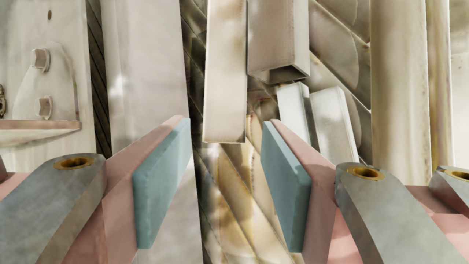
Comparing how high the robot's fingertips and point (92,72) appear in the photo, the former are lower.
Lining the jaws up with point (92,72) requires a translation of 17cm left and 3cm up.
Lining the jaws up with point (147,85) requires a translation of 5cm left and 2cm up.
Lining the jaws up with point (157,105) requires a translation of 4cm left and 1cm up.
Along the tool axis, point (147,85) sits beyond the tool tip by 4cm.
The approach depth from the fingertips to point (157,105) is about 4cm.
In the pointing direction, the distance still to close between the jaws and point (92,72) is 20cm.
